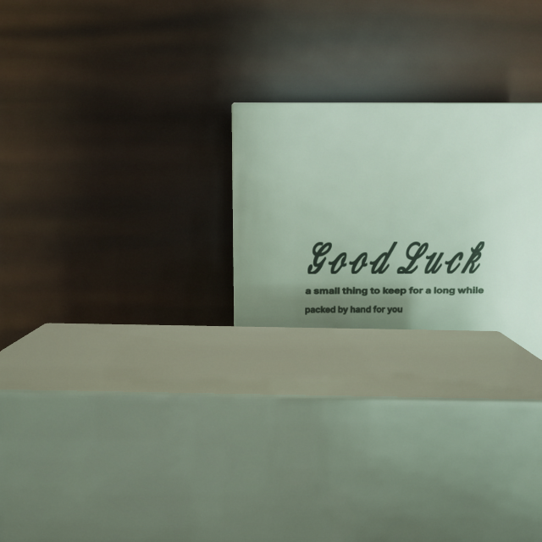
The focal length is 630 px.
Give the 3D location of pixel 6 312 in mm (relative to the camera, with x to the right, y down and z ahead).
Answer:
(-78, 12, 186)

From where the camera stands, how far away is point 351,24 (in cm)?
17.4

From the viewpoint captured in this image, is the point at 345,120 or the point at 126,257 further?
the point at 126,257

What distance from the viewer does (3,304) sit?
0.186 m

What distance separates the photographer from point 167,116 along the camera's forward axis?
17.7 cm

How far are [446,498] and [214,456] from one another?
0.028 metres

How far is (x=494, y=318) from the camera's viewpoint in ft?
0.501

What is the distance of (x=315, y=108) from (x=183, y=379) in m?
0.086

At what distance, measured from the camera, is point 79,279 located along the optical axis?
0.185 m

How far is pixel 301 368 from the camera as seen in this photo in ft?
0.271

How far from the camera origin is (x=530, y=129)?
14.5 cm

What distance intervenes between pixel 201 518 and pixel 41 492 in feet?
0.063

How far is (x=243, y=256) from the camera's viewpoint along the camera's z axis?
0.489ft

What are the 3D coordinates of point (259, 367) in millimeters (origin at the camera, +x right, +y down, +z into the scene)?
(-2, 13, 83)

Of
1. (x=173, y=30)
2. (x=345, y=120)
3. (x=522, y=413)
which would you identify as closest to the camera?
(x=522, y=413)

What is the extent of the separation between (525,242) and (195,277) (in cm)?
9.1

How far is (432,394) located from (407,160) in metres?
0.084

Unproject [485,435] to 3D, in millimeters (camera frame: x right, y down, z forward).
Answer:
(25, 19, 73)

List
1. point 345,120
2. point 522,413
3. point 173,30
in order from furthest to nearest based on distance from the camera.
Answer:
point 173,30 > point 345,120 > point 522,413

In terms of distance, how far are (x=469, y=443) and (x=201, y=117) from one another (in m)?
0.129

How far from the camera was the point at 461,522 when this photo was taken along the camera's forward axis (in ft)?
0.243

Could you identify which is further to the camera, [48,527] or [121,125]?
[121,125]

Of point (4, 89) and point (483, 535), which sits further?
point (4, 89)
